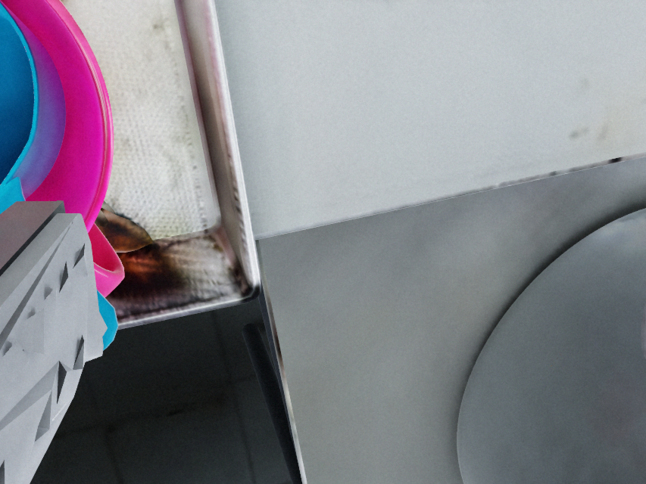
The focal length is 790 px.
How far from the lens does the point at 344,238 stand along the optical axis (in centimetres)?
51.5

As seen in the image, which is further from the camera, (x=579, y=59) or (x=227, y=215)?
(x=579, y=59)

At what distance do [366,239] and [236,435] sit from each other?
0.763 meters

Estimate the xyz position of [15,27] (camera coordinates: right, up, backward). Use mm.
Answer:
(-93, 65, -237)

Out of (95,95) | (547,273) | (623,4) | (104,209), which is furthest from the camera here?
(547,273)

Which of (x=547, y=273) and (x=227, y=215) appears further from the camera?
(x=547, y=273)

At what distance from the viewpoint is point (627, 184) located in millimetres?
551

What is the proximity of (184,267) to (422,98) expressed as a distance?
126 millimetres

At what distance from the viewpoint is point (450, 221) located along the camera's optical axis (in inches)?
20.83

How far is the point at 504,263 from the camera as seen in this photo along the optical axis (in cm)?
55.1

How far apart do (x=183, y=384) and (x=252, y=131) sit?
874 millimetres

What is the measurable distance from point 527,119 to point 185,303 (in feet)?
0.569

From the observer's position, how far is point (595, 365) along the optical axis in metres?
0.458

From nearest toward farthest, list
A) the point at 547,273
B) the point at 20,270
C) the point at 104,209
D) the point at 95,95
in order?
the point at 20,270
the point at 95,95
the point at 104,209
the point at 547,273

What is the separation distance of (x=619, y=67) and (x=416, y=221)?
0.190 m

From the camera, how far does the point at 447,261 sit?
1.771ft

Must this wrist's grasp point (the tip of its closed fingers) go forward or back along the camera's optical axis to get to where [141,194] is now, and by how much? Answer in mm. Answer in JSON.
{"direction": "forward", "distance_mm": 252}

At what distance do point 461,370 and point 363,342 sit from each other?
8.2cm

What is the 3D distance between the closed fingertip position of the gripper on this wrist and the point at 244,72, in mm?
262

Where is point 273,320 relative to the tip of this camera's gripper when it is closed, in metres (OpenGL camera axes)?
(-0.037, -0.049, -0.452)

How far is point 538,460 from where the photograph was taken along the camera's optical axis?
46.8 centimetres

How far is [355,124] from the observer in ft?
1.119

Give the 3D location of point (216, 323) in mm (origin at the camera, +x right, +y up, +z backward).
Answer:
(-153, -116, -1126)

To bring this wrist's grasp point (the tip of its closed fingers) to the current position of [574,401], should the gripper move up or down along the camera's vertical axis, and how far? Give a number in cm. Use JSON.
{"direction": "down", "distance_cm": 8.9}

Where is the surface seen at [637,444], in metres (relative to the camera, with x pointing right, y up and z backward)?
(0.161, -0.104, -0.406)

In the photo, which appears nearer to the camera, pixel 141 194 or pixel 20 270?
pixel 20 270

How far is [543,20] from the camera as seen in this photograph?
13.55 inches
